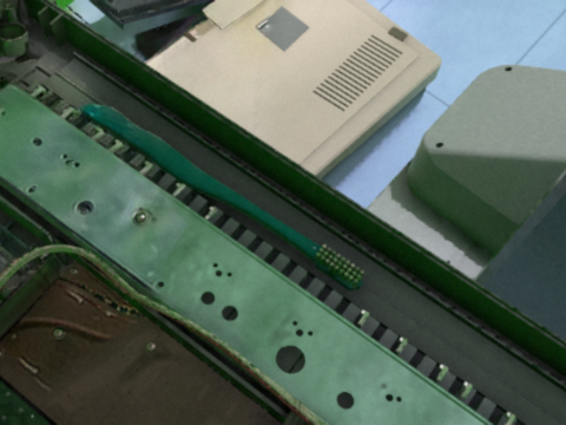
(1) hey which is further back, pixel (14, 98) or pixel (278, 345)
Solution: Pixel (14, 98).
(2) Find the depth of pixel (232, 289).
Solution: 0.352 meters.
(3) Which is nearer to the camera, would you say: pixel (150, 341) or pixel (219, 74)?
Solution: Pixel (150, 341).
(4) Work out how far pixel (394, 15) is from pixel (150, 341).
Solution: 1.369 meters.
